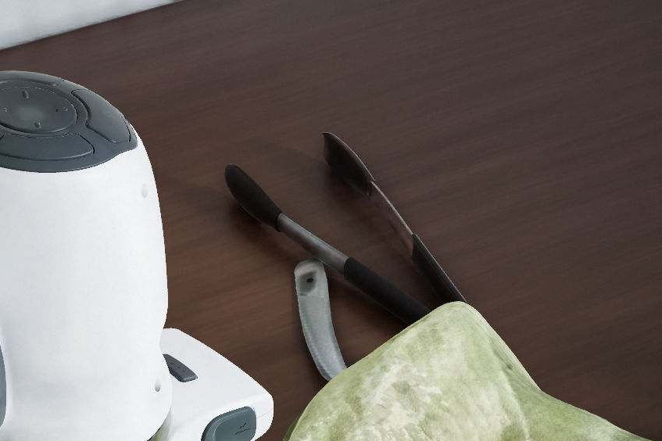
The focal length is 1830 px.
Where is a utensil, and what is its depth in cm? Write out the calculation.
Location: (310, 293)
Endpoints: (301, 324), (331, 317)
Size in pixels = √((331 − 301)² + (324 − 317)²) = 31 px
Physical size ≈ 2.1 cm
Distance = focal length × physical size ÷ size in pixels = 1830 × 2.1 ÷ 31 = 124.0 cm
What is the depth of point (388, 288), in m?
1.242
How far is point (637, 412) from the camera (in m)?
1.165
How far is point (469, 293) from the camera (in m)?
1.271
